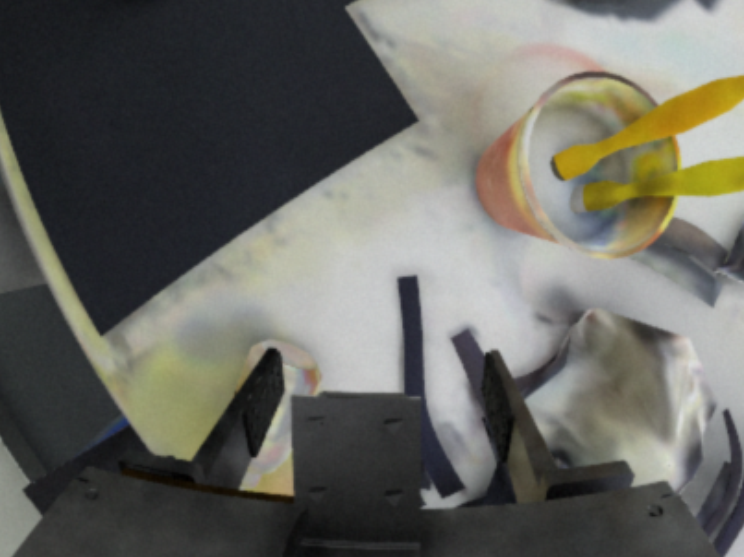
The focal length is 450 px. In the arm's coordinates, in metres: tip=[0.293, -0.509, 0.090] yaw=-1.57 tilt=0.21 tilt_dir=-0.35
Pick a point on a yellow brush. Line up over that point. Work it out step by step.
Yellow brush: at (726, 181)
Going straight down, the gripper lands at: (377, 302)
Offset right in the picture ≈ 0.198 m
Offset up in the picture ≈ 0.095 m
Picture right, in the arm's axes = (cos(yaw), sin(yaw)) = (cos(-1.57), sin(-1.57)) = (0.001, -1.000)
Picture up, in the arm's axes = (-sin(yaw), cos(yaw)) = (1.000, 0.001)
Move = offset right × picture right + offset up × picture up = 0.198 × (0.001, -1.000) + 0.095 × (1.000, 0.001) = (0.095, -0.198) m
Goal = tip + move = (0.293, -0.509) + (0.095, -0.198) = (0.388, -0.707) m
Length of the move = √(0.095² + (-0.198)²) = 0.220 m
Lined up to begin with (within 0.02 m)? 0.220 ≥ 0.02, so no
